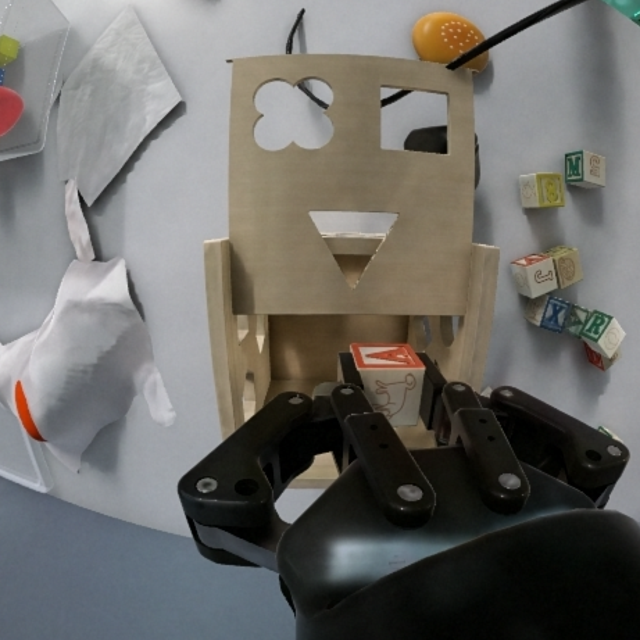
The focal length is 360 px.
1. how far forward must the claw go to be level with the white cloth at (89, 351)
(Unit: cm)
11.3
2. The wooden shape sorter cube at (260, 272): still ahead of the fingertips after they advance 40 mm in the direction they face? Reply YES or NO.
NO.
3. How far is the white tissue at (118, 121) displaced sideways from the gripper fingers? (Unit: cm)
21.1 to the left
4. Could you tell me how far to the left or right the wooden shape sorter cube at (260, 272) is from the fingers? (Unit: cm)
5.9 to the left
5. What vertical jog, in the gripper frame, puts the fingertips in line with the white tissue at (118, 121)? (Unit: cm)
17.9 up
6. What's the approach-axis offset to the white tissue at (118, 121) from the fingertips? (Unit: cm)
14.7
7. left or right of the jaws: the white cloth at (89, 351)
left
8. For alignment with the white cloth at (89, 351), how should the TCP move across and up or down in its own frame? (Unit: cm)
24.3 to the left; 3.2 down
